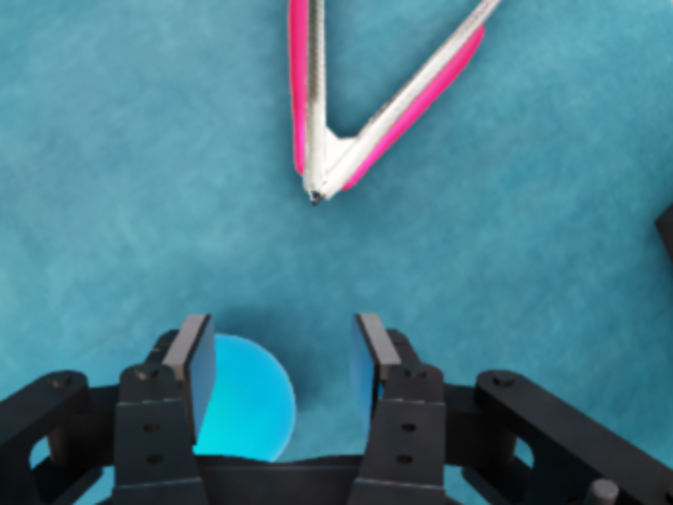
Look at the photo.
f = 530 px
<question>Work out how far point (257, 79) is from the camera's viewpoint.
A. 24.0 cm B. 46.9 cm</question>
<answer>A</answer>
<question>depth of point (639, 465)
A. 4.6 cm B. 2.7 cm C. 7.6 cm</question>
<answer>C</answer>
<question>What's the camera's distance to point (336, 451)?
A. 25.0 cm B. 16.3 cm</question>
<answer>A</answer>
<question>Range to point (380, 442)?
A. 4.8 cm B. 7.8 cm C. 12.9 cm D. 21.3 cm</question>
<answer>B</answer>
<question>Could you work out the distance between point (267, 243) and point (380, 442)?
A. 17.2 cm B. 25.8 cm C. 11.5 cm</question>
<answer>A</answer>
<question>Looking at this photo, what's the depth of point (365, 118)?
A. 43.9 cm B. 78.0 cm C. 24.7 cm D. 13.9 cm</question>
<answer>C</answer>
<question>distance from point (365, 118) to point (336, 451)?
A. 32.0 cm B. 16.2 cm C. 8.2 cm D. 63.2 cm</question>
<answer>B</answer>
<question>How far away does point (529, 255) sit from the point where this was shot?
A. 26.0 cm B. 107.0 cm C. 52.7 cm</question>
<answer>A</answer>
